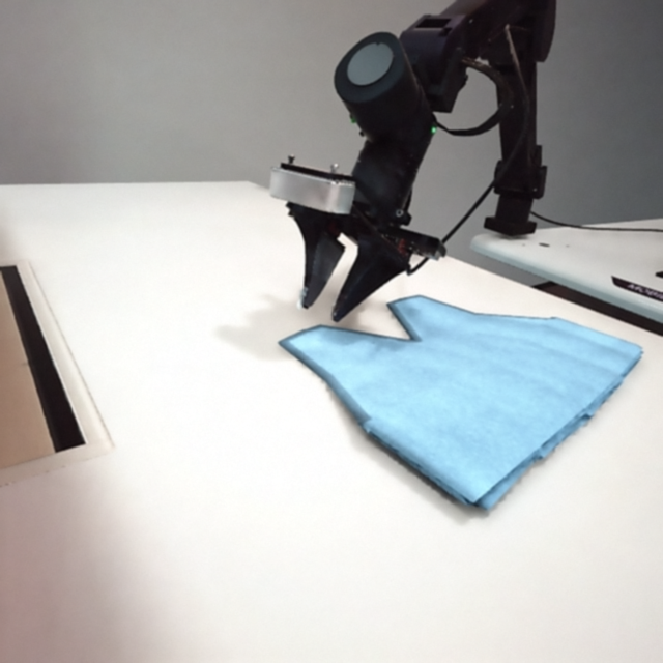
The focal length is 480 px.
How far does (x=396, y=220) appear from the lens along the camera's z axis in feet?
1.392

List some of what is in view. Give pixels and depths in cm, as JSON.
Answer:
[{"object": "sleeveless shirt", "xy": [479, 430], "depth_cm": 31.0}]

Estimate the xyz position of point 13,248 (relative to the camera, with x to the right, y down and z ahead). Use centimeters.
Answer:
(-40.2, -10.6, 60.7)

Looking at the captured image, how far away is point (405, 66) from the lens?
0.360 metres

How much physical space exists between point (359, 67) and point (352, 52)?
2.0cm

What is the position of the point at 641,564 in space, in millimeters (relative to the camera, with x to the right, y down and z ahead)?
(160, 120, 248)

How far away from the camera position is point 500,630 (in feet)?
0.685

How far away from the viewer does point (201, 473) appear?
0.278 meters

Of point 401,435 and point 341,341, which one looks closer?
point 401,435

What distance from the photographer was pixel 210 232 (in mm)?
756

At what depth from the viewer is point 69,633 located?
192 millimetres

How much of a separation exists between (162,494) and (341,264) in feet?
1.491

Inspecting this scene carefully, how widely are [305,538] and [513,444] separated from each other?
143 mm

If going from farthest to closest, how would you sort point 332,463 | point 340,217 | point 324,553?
point 340,217 > point 332,463 > point 324,553

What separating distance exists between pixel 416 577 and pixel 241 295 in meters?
0.367

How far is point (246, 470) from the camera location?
11.17 inches

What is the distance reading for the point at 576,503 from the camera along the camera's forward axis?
0.283 metres
